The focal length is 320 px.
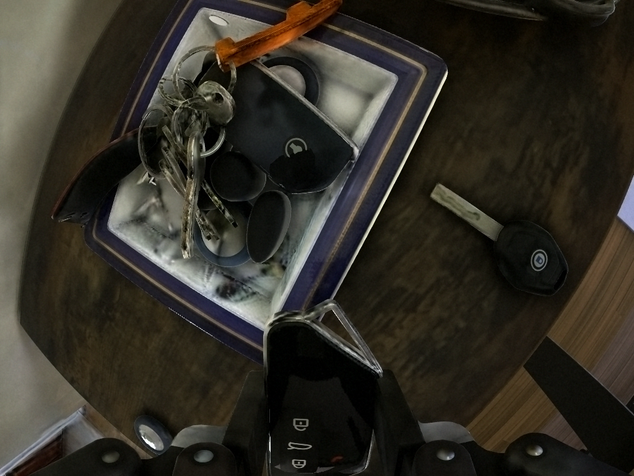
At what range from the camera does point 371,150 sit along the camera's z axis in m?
0.125

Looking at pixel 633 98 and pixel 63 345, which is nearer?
pixel 633 98

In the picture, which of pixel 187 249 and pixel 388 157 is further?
pixel 388 157

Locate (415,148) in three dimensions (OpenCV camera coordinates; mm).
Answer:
(48, -43, 145)

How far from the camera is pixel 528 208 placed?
139 millimetres

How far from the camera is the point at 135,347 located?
187 mm

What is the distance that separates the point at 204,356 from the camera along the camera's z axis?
0.178m

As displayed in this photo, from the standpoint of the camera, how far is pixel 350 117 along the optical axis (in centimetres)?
14.3

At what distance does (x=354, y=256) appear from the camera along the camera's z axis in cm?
13.0

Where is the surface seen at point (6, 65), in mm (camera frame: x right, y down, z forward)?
(-201, -112, 112)

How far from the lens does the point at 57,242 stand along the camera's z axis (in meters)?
0.189

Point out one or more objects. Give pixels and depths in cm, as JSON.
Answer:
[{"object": "black car key", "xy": [543, 271], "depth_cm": 13.0}, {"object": "black key fob", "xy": [230, 165], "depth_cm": 12.5}]

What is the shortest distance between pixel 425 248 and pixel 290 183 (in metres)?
0.074

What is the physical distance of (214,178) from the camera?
0.415 ft

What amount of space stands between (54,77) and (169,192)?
0.478 feet

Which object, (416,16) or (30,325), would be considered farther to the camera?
(30,325)

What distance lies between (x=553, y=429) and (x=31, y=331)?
1.589 meters

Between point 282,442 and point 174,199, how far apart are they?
13.3 centimetres
